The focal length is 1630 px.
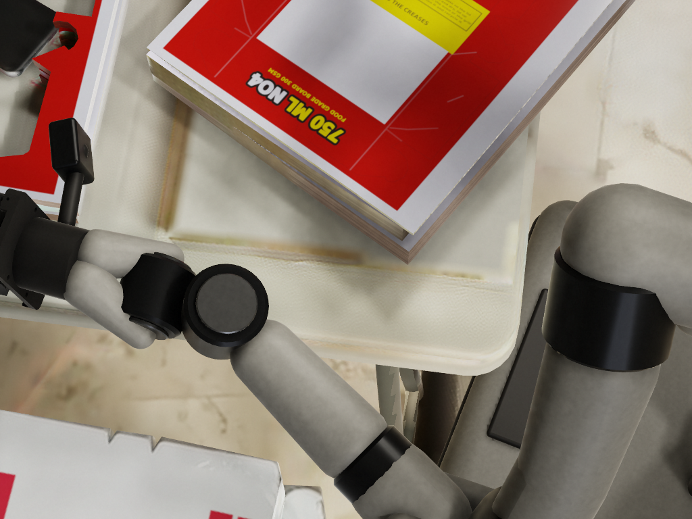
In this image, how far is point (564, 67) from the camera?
4.790 feet

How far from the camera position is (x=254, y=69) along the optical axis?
1.438 metres

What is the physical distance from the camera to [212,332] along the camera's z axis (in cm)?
120.6

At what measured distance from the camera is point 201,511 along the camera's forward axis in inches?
50.44

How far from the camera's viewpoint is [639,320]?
3.458 feet

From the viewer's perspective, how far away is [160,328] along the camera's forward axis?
123.9 centimetres

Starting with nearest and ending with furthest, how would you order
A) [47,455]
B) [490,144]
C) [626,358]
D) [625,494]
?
[626,358] → [47,455] → [490,144] → [625,494]

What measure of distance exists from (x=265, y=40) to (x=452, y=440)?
0.680 metres

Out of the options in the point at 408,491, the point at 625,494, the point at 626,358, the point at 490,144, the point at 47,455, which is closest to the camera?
the point at 626,358

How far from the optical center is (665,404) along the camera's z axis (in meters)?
1.937

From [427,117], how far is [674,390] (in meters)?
0.683

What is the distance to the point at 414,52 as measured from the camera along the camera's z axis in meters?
1.436

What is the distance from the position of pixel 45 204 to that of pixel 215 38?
0.211m

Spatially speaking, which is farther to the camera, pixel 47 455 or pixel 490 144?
pixel 490 144

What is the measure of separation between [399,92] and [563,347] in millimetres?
411

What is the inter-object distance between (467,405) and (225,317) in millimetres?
804

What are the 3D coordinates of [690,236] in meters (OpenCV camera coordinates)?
(0.221, -0.015, 1.044)

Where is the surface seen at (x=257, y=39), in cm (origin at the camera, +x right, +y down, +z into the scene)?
(-7.9, -19.6, 145.0)

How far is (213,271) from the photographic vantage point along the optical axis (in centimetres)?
121.8

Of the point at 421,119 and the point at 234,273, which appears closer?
the point at 234,273

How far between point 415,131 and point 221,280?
0.907ft

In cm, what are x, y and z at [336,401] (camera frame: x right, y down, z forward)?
(-0.7, 10.5, 120.7)
